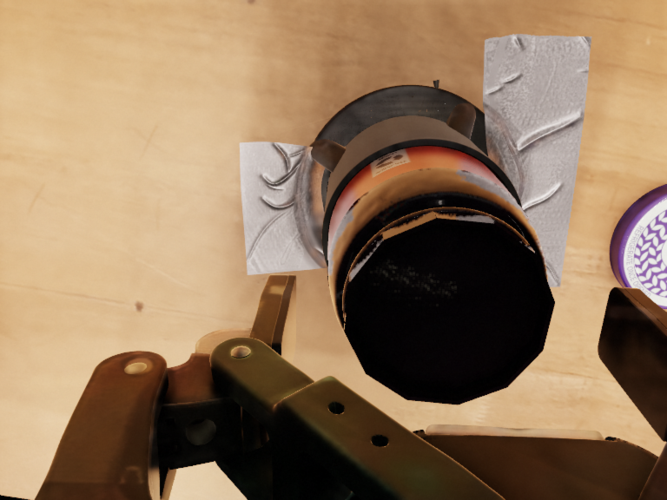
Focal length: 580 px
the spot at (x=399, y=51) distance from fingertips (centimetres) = 14
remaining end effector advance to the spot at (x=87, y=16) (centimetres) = 13
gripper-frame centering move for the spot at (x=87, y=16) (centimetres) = left by 15, up by 8
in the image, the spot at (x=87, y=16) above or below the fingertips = above
